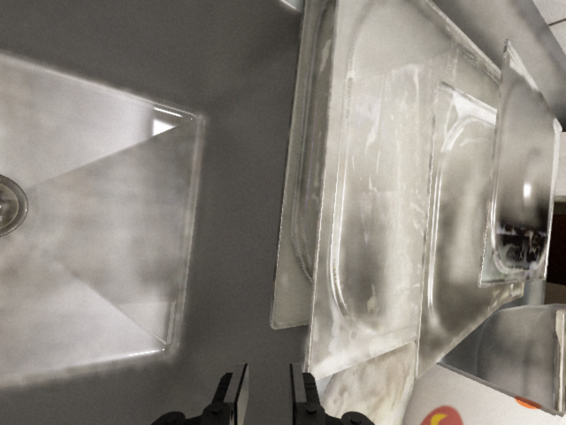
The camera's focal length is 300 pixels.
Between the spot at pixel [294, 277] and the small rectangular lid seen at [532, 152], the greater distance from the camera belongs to the small rectangular lid seen at [532, 152].
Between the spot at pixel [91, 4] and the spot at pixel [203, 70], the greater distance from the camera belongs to the spot at pixel [203, 70].
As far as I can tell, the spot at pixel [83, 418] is 30.6 centimetres from the camera.
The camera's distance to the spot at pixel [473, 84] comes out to 34.2 centimetres.
